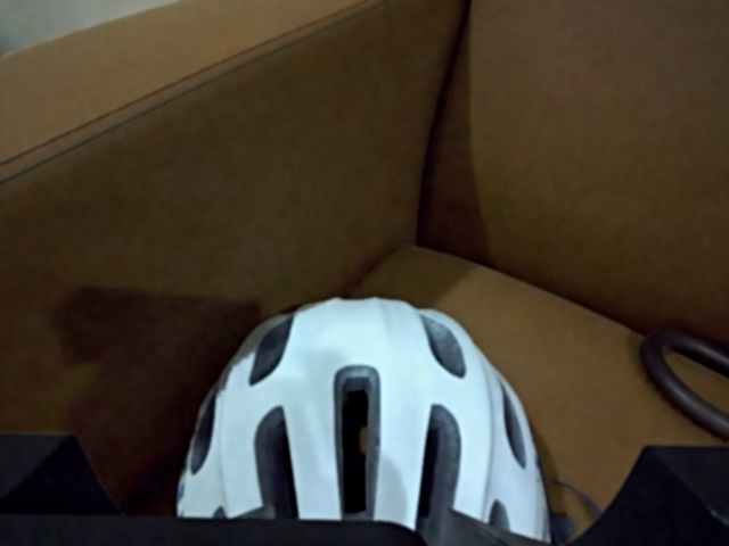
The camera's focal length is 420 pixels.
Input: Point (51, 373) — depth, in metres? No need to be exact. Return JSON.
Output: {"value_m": 0.19}
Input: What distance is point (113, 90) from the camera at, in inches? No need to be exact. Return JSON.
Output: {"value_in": 7}
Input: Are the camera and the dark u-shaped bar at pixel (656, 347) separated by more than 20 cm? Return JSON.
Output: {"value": true}
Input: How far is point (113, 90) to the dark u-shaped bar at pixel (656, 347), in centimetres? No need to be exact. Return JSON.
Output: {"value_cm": 43}
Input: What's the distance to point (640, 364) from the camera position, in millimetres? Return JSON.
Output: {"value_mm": 369}
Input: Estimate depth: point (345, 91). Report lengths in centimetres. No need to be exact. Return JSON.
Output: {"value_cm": 28}
